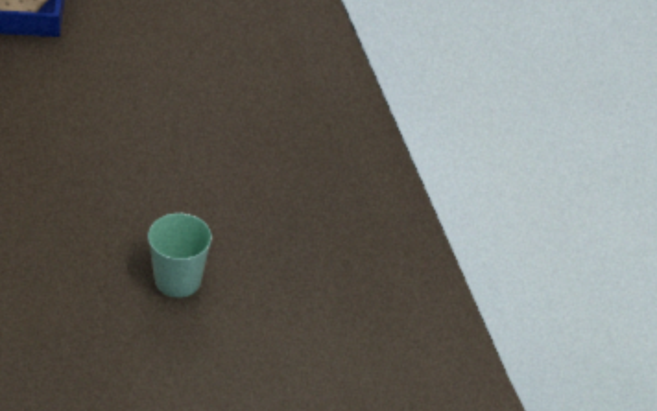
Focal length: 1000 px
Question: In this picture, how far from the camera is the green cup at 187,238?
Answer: 125 cm

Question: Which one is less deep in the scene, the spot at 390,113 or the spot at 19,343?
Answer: the spot at 19,343

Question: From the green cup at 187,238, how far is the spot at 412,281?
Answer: 30 cm

